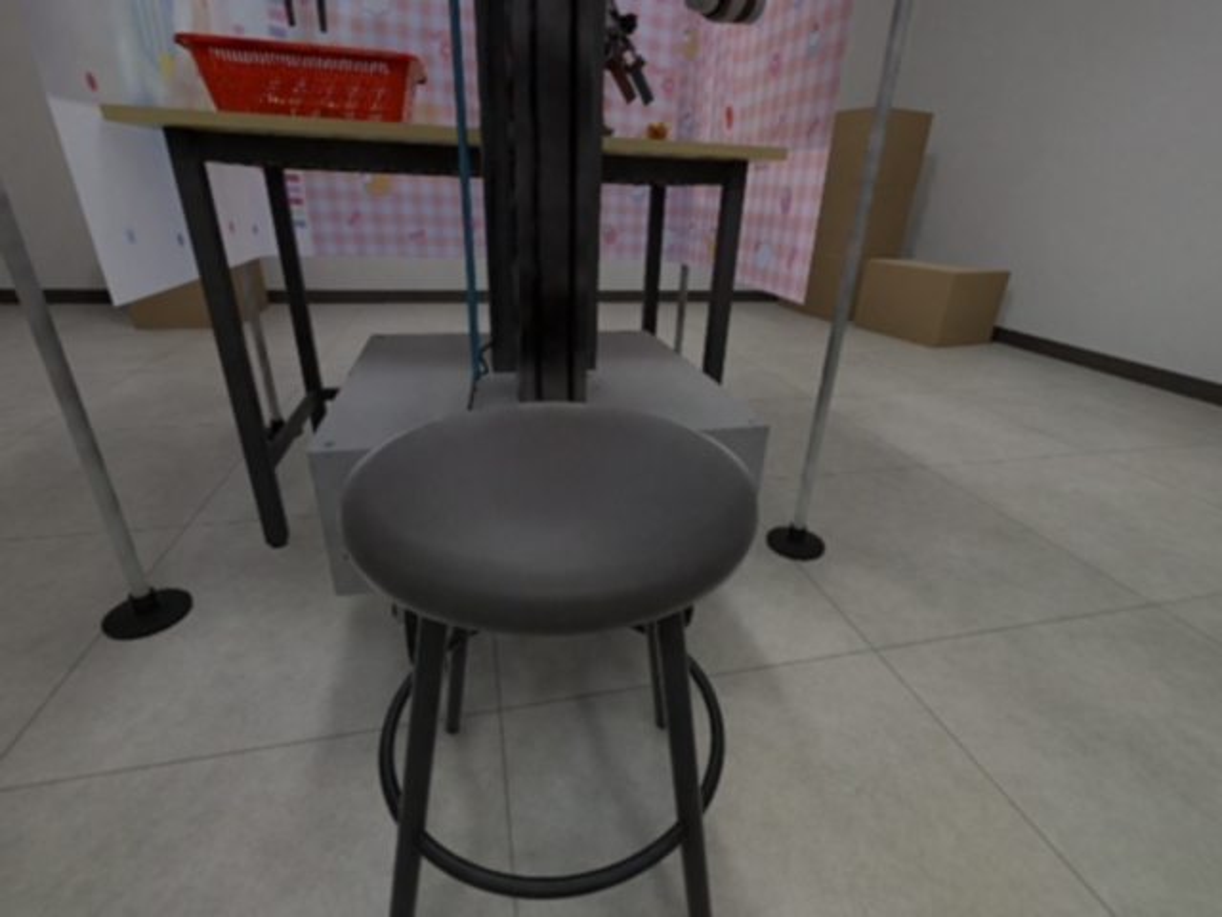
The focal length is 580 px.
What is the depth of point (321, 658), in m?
0.877
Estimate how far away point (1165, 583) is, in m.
1.139
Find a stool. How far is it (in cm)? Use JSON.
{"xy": [577, 532], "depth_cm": 36.2}
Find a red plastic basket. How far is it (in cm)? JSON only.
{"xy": [398, 86], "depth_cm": 96.0}
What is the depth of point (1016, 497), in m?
1.455
